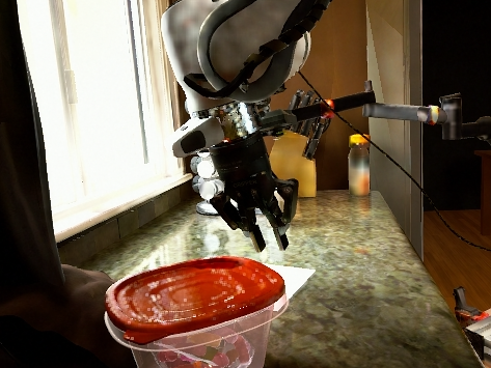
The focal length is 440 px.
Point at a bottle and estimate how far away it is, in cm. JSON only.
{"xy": [357, 186], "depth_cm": 131.0}
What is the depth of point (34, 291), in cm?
48.5
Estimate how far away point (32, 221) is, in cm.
51.5
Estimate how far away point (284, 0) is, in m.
0.409
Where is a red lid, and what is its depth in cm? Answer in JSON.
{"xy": [206, 281], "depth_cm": 45.6}
